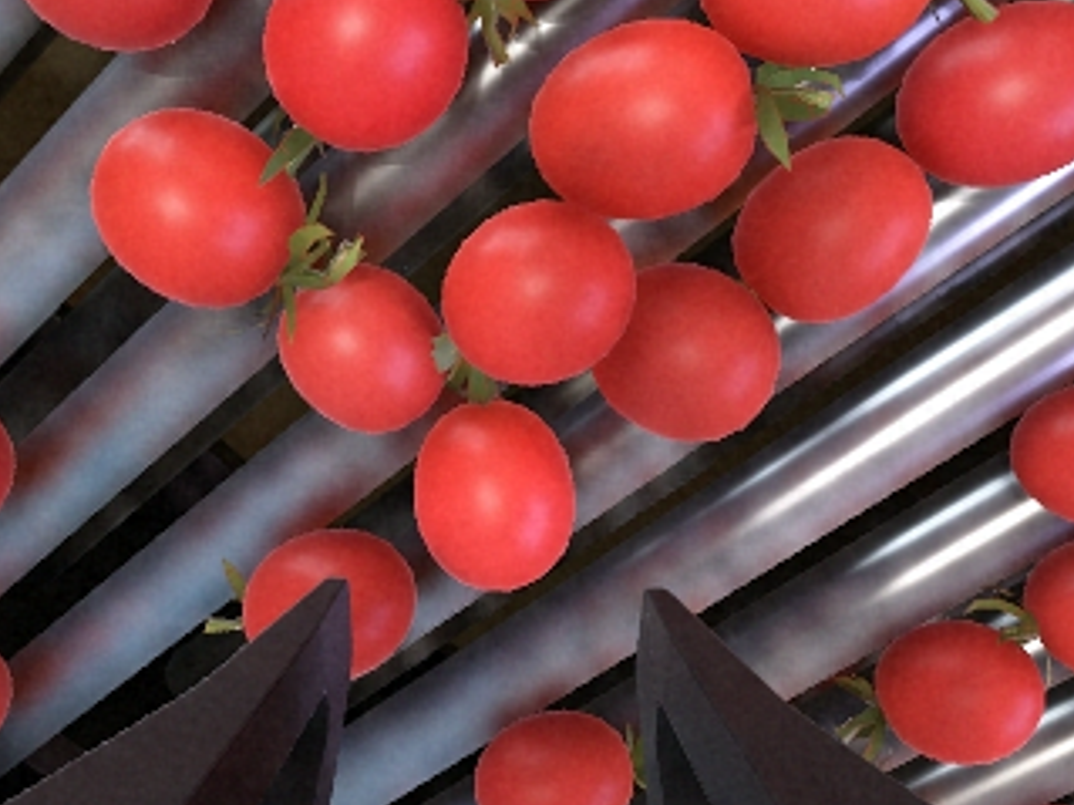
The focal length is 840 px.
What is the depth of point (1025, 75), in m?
0.105
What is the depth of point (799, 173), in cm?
11.7
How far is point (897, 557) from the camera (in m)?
0.163
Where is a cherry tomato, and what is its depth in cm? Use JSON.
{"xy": [493, 517], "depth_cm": 12.8}
